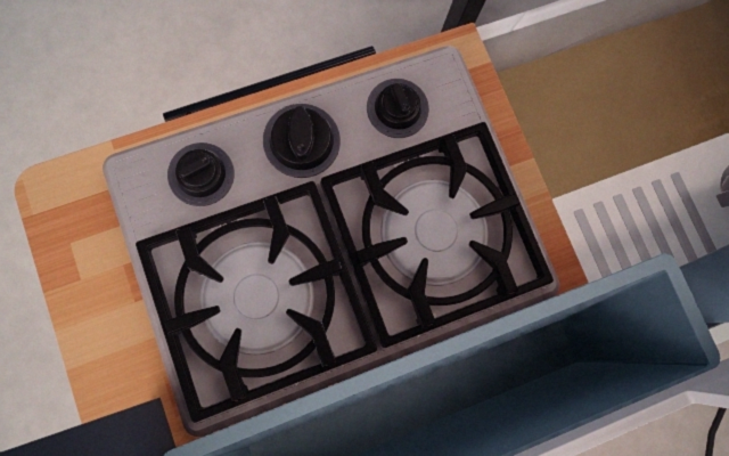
<question>what depth is the knob at (301,138) at
(A) 136.2 centimeters (B) 42.9 centimeters (C) 24.1 centimeters (D) 76.4 centimeters</question>
<answer>B</answer>
<question>In this picture, how far from the camera is point (526,201)?
(A) 32.5 centimeters (B) 22.6 centimeters (C) 67.2 centimeters (D) 46.7 centimeters</question>
<answer>D</answer>
<question>distance camera point (616,382)
(A) 61.6 centimeters (B) 30.5 centimeters</question>
<answer>B</answer>
<question>What is the Euclidean distance between point (270,425) and point (204,396)?
(A) 17.6 centimeters (B) 27.8 centimeters</question>
<answer>A</answer>
<question>depth of point (64,244)
(A) 22.6 centimeters (B) 43.6 centimeters (C) 162.8 centimeters (D) 84.3 centimeters</question>
<answer>B</answer>
<question>What is the depth value of point (455,58)?
(A) 9.6 centimeters (B) 16.3 centimeters (C) 27.7 centimeters (D) 47.3 centimeters</question>
<answer>D</answer>
